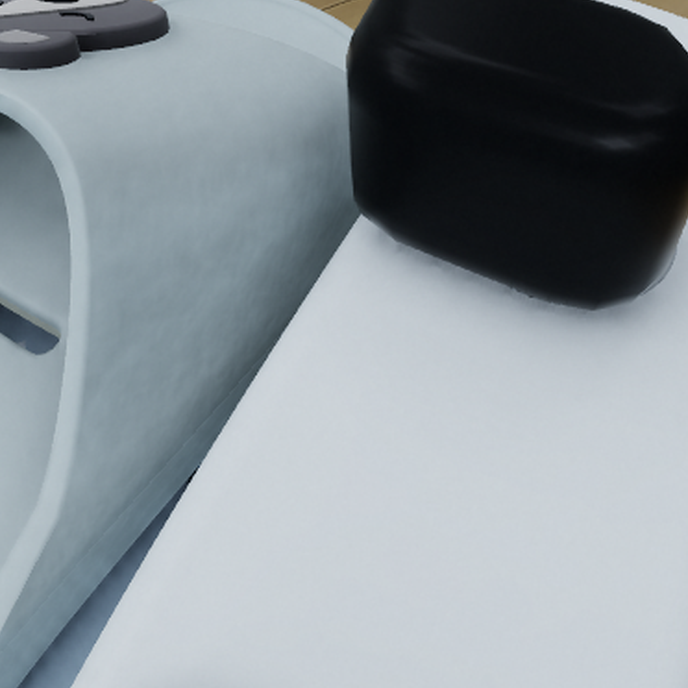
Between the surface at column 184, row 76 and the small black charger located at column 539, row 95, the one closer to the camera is the small black charger located at column 539, row 95.
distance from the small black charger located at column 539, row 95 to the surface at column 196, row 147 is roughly 0.041 metres
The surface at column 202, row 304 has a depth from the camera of 0.079 metres.
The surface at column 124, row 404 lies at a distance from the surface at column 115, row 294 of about 0.014 metres.
